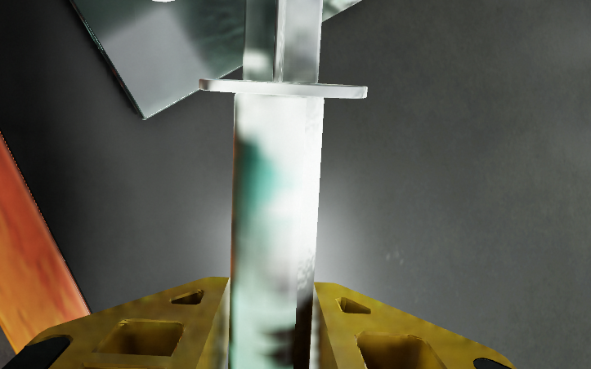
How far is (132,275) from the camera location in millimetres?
145

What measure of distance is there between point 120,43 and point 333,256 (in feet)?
0.345

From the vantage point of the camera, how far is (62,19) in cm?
13.1

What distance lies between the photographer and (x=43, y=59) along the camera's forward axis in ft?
0.426

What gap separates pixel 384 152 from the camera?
0.596 feet

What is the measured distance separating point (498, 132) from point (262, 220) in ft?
0.519

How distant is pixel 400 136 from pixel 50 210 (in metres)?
0.129

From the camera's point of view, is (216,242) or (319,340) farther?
(216,242)

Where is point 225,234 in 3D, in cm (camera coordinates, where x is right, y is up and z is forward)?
(-2.4, -1.7, 15.7)

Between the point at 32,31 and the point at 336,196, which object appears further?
the point at 336,196

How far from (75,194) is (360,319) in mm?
99

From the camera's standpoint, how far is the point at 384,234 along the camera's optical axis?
184 mm

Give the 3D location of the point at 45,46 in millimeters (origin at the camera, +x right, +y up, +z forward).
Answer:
(-74, 41, 130)

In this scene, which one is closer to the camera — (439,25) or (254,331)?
(254,331)

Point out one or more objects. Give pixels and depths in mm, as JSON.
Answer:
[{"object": "syringe", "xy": [283, 41], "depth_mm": 79}]

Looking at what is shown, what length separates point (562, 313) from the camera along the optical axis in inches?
9.02

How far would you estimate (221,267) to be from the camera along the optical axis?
6.20 inches

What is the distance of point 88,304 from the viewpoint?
14.0 cm
